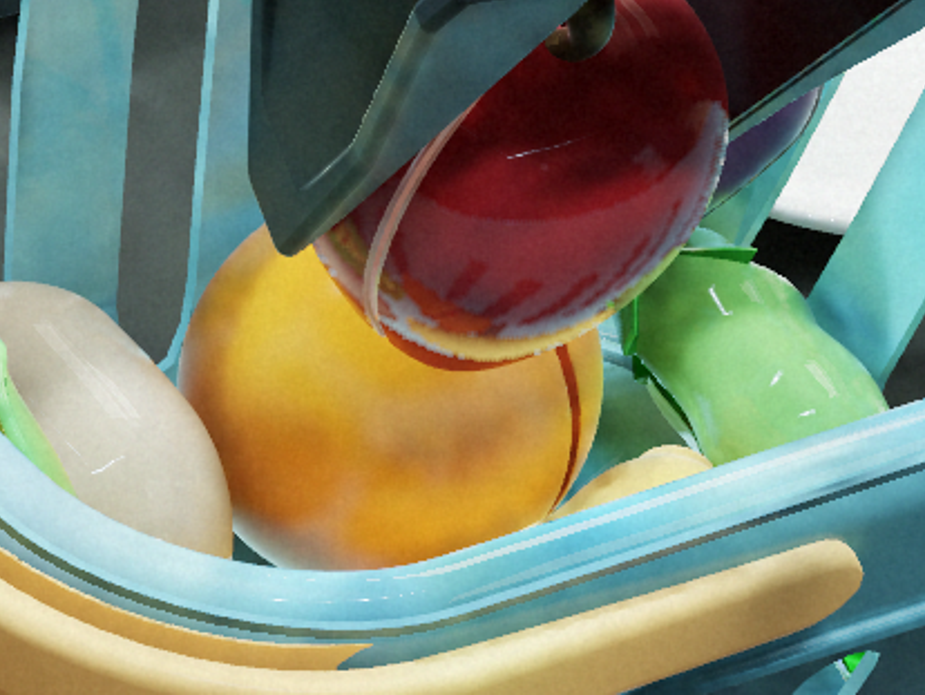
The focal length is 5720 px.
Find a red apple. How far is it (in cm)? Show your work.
Pixel: (490, 246)
Edge pixels: (409, 356), (710, 35)
Size in the image = sqrt((710 - 409)^2 + (356 - 35)^2) = 440 px
Actual size ≈ 5.4 cm
Depth = focal length * actual size / size in the image = 5720 * 5.4 / 440 = 70.2 cm
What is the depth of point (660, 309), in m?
0.820
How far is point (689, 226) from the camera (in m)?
0.690
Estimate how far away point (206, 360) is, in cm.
77.2
